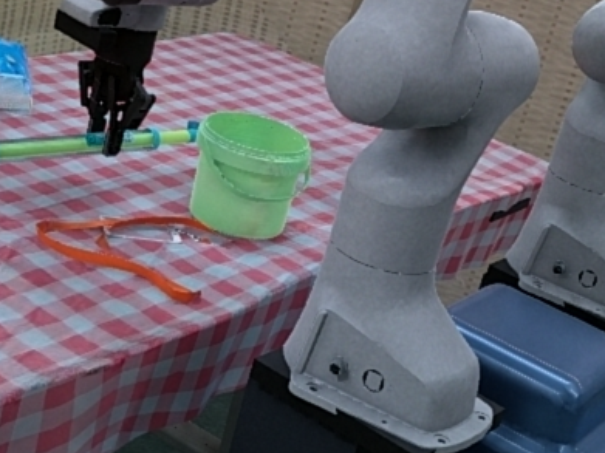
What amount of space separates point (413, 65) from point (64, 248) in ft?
1.71

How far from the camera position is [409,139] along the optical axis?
1.34 m

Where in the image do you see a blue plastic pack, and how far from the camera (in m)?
[8,74], 1.896 m

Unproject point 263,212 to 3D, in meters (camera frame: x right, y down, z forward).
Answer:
(-0.048, -0.017, 1.704)

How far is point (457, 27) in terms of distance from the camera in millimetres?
1230

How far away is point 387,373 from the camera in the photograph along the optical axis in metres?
1.33

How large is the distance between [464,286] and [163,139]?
123.9 centimetres

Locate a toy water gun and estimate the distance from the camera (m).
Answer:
(41, 147), 1.636 m

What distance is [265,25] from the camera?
2.79 m

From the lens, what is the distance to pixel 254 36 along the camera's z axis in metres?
2.81

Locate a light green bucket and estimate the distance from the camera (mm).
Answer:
(256, 172), 1664 mm

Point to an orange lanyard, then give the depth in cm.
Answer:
[149, 228], 166.6 cm

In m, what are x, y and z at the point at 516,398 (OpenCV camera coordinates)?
(0.232, 0.186, 1.521)

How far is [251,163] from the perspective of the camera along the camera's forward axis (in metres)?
1.66

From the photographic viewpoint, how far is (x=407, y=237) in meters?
1.32

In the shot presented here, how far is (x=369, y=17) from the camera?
4.014ft

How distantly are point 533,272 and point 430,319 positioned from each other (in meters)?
0.45

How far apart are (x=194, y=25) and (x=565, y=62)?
29.93 inches

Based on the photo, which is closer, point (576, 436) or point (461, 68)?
point (461, 68)
